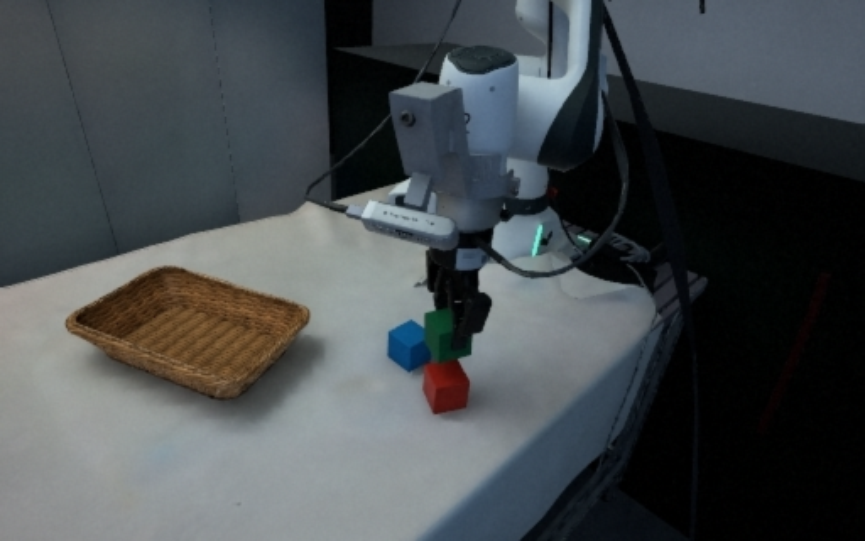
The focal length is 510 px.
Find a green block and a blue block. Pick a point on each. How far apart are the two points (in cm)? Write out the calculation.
Green block: pixel (441, 320), depth ~ 66.3 cm
Blue block: pixel (411, 337), depth ~ 75.6 cm
Gap across the image ~ 5.5 cm
Depth gap = 75.6 - 66.3 = 9.3 cm
Total distance = sqrt(gap across the image**2 + depth gap**2) = sqrt(5.5**2 + 9.3**2) = 10.8 cm
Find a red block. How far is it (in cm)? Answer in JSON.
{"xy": [451, 386], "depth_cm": 67.5}
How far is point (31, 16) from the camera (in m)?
1.195
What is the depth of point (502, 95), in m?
0.490
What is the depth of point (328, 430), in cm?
65.9
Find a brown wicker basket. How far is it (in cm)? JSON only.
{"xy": [186, 325], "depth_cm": 80.8}
